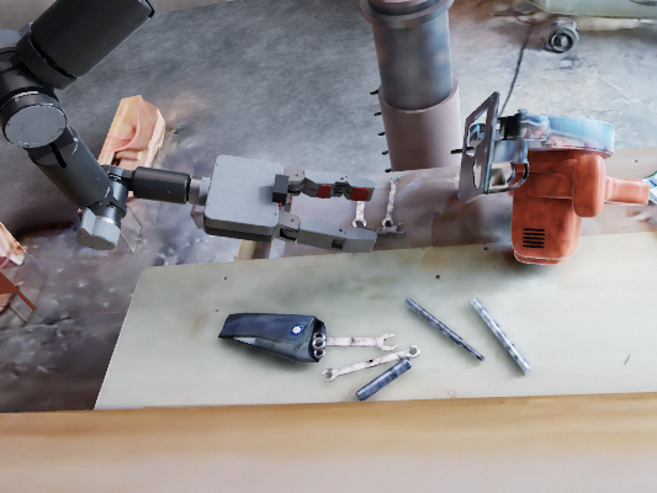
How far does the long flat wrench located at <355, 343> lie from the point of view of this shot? Around 954 mm.
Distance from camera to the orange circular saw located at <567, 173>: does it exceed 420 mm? yes
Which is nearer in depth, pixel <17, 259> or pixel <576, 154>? Pixel <576, 154> is the nearer one.
